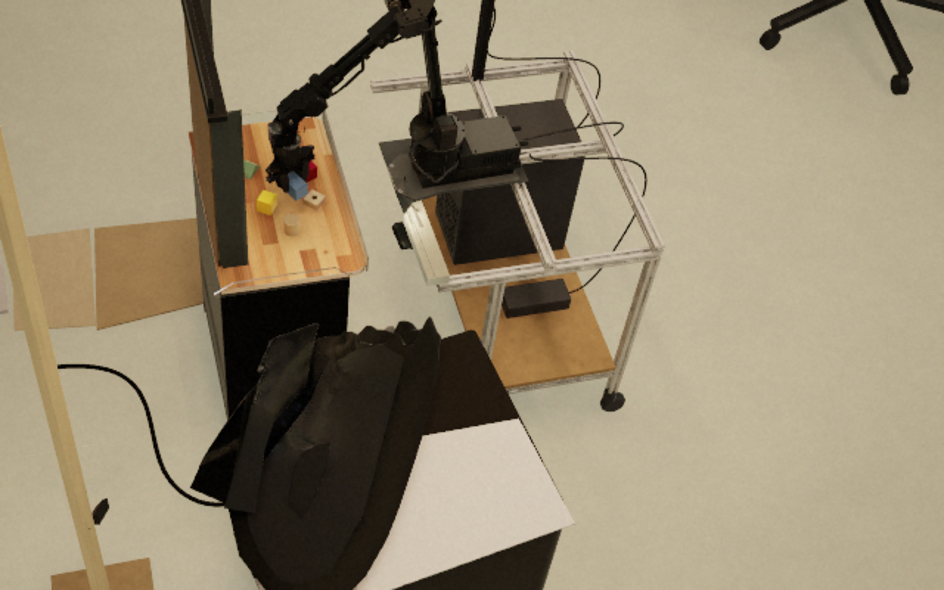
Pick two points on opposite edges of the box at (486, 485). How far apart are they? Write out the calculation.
Actual span ~ 26.5 cm
Edge pixels: (414, 460), (570, 514)
Apparent span = sqrt((570 - 414)**2 + (514 - 460)**2) = 165 px
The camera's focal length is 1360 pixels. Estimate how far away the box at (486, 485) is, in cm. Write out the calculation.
Depth = focal length * actual span / apparent span = 1360 * 26.5 / 165 = 218.4 cm
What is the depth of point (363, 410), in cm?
218.3
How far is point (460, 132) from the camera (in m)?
2.44
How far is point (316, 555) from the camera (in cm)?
204.6
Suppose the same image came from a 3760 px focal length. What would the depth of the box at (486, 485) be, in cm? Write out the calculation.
Depth = focal length * actual span / apparent span = 3760 * 26.5 / 165 = 603.9 cm
